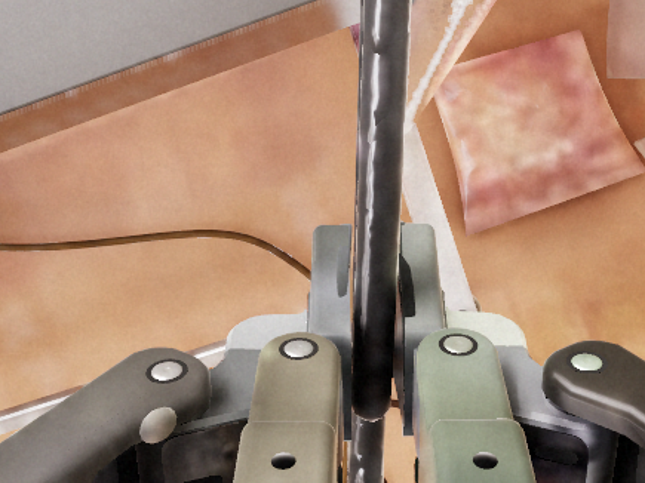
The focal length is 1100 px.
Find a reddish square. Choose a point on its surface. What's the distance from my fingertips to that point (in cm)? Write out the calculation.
Where the fingertips would meet: pixel (370, 272), depth ≈ 20.6 cm
Reddish square: pixel (507, 144), depth ≈ 87.8 cm
Forward = object depth - fingertip depth = 87.8 - 20.6 = 67.2 cm
Right of the fingertips ≈ 12.1 cm
Down from the fingertips ≈ -6.8 cm
Straight-line distance = √(forward² + right² + down²) = √(67.2² + 12.1² + (-6.8)²) = 68.6 cm
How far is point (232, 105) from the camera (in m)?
0.920
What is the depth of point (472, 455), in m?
0.133
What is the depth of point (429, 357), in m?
0.158
